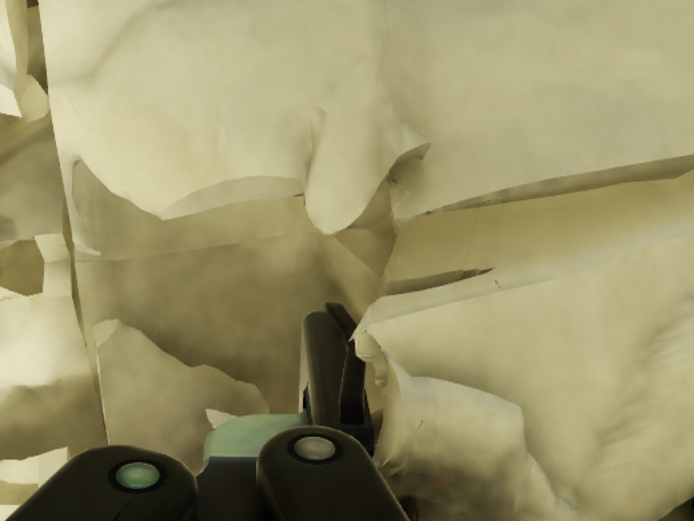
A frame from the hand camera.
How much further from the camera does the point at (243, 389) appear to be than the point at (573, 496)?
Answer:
That's about 0.042 meters.
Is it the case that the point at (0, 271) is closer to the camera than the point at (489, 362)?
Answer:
No.
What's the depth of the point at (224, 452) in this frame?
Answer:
Estimated at 0.131 meters.
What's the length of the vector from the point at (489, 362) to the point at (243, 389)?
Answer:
About 0.050 meters.
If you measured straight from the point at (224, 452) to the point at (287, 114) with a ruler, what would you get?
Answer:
Looks like 0.039 meters.
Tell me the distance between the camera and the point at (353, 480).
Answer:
Maybe 0.117 meters.
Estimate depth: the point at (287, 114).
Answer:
Depth: 0.132 meters.
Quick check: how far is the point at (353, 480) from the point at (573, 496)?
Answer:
They're about 0.027 meters apart.
